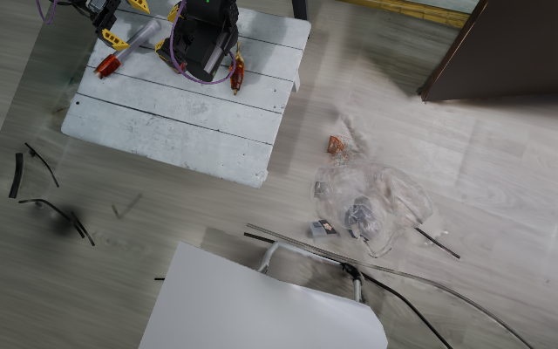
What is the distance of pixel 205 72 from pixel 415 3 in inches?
36.50

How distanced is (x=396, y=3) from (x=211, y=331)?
121.7cm

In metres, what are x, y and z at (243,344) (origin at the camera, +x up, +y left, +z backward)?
(-0.439, 0.091, -0.924)

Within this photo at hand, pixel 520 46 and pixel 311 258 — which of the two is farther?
pixel 311 258

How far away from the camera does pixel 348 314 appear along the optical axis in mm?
902

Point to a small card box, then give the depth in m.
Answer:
(324, 229), 1.160 m

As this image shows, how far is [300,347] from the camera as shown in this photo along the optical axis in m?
0.90

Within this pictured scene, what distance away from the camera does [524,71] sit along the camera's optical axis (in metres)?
1.01

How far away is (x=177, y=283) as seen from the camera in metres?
0.98

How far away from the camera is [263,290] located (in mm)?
943

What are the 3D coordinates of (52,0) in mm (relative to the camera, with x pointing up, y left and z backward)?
(406, 528, -833)

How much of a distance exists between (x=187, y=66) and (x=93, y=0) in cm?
32.0

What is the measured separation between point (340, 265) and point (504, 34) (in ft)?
2.48

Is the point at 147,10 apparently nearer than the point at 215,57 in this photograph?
No

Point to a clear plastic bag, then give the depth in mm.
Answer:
(373, 188), 1117 mm

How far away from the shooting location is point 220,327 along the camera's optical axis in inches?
37.02

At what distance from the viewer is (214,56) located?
2.235 feet

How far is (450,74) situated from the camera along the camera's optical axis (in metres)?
1.01

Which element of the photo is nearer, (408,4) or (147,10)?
(147,10)
